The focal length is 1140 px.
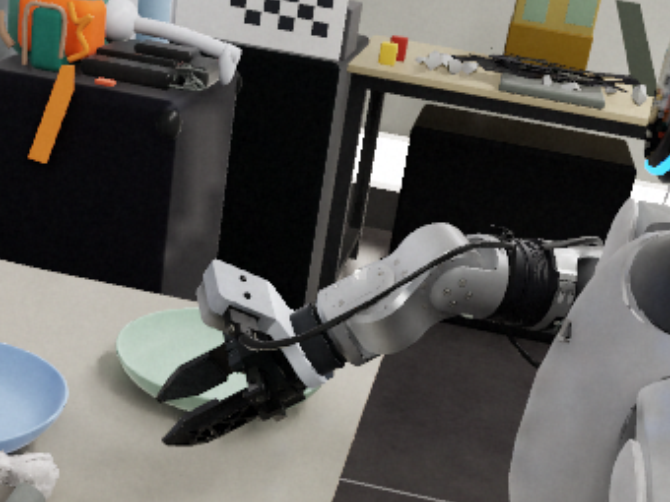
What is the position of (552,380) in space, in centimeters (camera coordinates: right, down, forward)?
(10.2, 6.1, 53.2)

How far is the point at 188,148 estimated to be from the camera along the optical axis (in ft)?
6.195

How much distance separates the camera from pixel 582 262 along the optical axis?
0.834m

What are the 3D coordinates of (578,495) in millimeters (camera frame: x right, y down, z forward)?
(102, 102, 469)

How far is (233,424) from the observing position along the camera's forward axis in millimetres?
796

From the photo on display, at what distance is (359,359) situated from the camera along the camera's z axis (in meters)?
0.795

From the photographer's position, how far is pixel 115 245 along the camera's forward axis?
1.853m

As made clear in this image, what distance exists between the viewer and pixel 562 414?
0.497 meters

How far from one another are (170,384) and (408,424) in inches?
78.02

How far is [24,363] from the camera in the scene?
96.3 centimetres

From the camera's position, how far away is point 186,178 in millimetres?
1911

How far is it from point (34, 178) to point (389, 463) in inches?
43.98

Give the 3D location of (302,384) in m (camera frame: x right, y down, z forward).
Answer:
(-0.023, 0.096, 0.806)

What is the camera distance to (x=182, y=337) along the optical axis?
1092mm

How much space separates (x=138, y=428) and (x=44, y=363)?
0.100 metres
